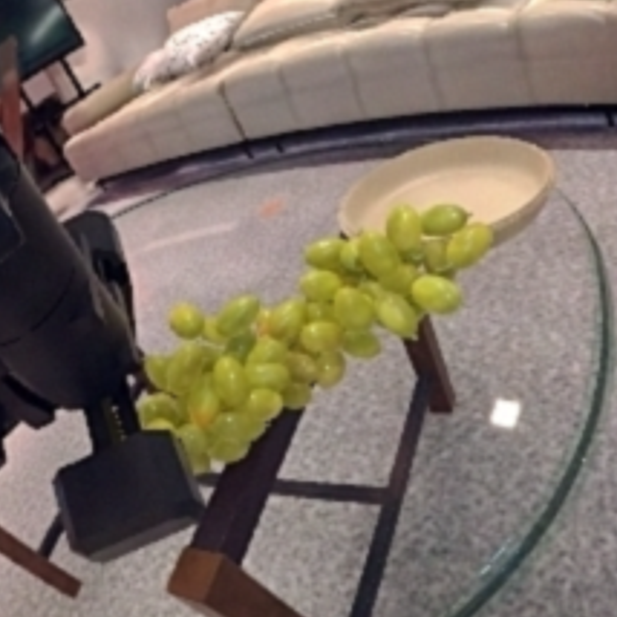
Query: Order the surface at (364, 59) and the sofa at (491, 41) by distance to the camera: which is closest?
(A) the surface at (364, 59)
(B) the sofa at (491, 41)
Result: B
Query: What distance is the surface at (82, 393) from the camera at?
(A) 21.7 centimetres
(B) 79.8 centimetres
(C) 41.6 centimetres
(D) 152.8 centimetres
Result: A
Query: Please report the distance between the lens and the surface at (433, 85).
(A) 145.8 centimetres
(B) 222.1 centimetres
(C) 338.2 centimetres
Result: A
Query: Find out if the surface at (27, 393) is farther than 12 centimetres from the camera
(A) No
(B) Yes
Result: B
